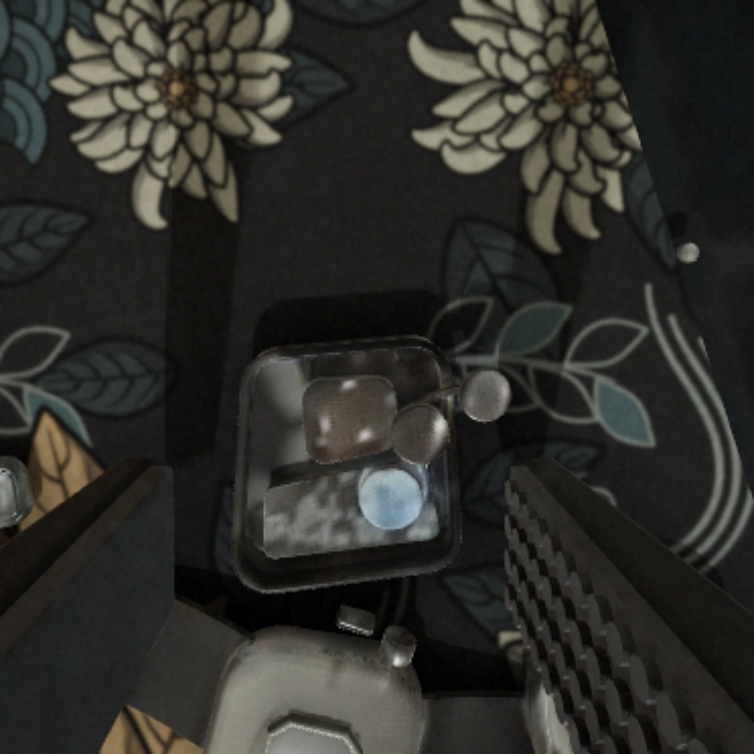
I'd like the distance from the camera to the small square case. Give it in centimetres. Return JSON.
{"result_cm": 9.3}
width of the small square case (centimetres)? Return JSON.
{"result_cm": 3.4}
